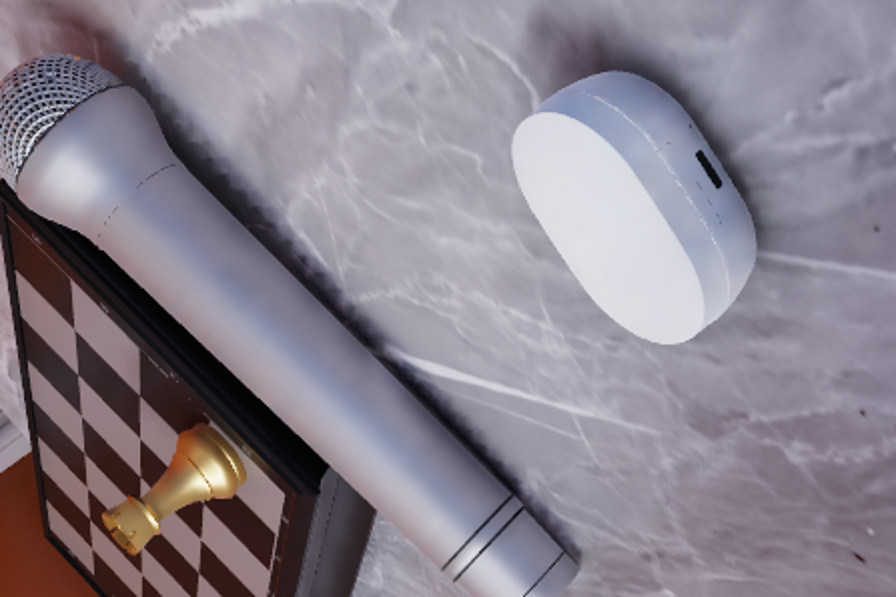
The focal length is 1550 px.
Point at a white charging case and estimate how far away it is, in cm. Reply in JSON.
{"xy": [592, 149], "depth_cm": 31.4}
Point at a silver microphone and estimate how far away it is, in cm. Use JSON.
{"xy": [227, 289], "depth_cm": 47.8}
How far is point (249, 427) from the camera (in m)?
0.494
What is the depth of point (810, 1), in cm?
28.6
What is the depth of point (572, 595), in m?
0.501
